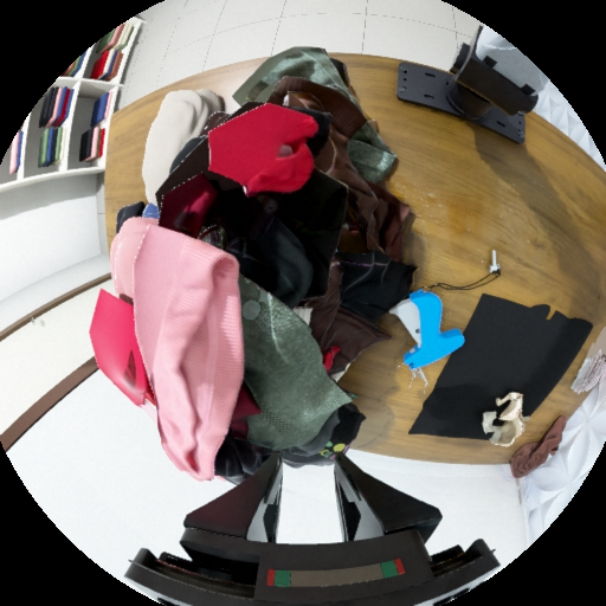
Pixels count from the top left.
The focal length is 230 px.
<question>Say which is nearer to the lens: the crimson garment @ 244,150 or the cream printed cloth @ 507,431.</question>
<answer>crimson garment</answer>
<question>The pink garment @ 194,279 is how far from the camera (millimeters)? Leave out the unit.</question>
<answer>137</answer>
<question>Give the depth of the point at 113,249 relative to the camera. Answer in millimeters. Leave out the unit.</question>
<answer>262</answer>
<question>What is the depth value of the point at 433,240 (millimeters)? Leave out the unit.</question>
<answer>276</answer>
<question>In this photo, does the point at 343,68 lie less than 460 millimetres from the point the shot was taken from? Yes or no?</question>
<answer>Yes.</answer>
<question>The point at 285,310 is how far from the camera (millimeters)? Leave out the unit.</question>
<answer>149</answer>
